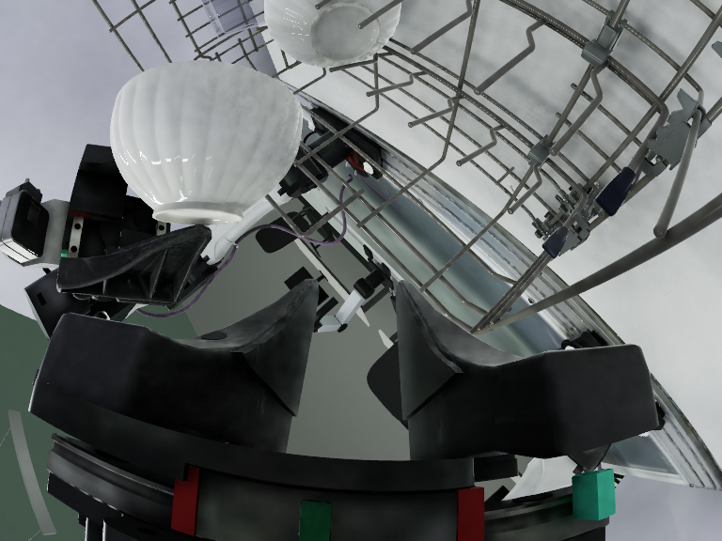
Estimate how far from the lens point column 449, row 111 is. Reply in plain English.
Approximately 21.3 cm.
In this picture, how far from the camera is the white bowl at column 170, row 130? Reply in plain English.
It's 11.3 cm away.
Quick one: depth of the grey wire dish rack at column 572, row 235? Reply in plain English.
The camera is 18.5 cm from the grey wire dish rack at column 572, row 235.
Which would the camera see as farther away: point column 138, row 190 or point column 158, row 267? Reply in plain English.
Point column 158, row 267 is more distant.
So how far away from us is point column 477, row 239 in this picture? Reply in plain English.
It's 29.8 cm away.
Relative to the camera, is point column 354, row 193 nearer than point column 51, row 173?
yes
Give me the depth of point column 250, row 422. Reply in plain English.
Somewhere near 7.1 cm.
